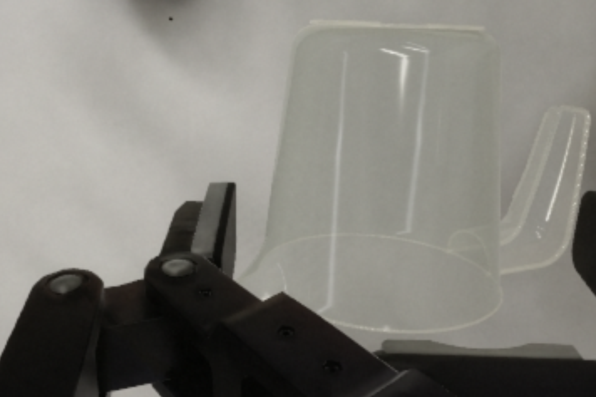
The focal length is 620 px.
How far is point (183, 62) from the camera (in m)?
0.23
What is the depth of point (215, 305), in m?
0.10
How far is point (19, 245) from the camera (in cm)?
25.6
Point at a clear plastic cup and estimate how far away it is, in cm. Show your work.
Pixel: (359, 154)
Endpoints: (385, 331), (458, 25)
Apparent size = √((458 − 385)² + (331 − 25)²) = 315 px
Physical size ≈ 8.8 cm
Distance from the camera = focal length × physical size / apparent size = 620 × 8.8 / 315 = 17.3 cm
